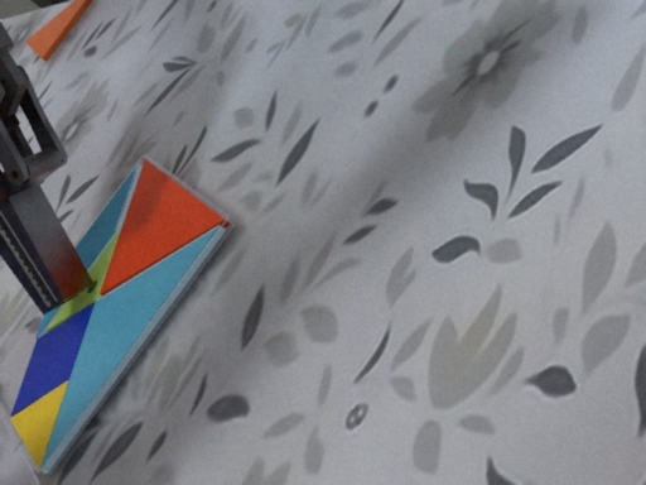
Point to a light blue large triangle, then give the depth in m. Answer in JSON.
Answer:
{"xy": [130, 312], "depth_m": 0.760}

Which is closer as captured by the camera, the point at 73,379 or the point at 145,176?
the point at 73,379

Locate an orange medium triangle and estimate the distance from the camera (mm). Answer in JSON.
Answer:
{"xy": [44, 38], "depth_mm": 1167}

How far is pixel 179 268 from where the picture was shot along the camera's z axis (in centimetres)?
74.7

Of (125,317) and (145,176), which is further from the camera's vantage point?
(145,176)

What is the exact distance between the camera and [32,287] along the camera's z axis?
0.806 metres

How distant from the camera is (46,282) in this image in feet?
2.625

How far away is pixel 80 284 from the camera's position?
80.9cm

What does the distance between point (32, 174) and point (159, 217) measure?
65mm

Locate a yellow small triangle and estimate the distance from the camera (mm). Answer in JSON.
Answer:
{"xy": [37, 414], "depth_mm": 775}

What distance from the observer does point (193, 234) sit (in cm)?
75.7

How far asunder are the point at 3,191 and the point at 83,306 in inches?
2.75

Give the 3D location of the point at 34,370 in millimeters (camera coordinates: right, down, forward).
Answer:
(-143, 64, 809)

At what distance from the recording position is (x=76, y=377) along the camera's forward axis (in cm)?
76.5

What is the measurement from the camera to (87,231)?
2.837ft

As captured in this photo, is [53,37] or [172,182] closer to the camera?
[172,182]

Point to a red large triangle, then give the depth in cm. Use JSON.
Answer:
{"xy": [160, 209], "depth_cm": 80.6}

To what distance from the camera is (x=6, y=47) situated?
2.605 ft

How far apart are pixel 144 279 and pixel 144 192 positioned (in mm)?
78

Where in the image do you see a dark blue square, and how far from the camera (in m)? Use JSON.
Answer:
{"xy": [52, 373], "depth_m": 0.790}

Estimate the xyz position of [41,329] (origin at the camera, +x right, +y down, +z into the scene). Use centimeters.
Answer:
(-14.5, 4.4, 83.5)
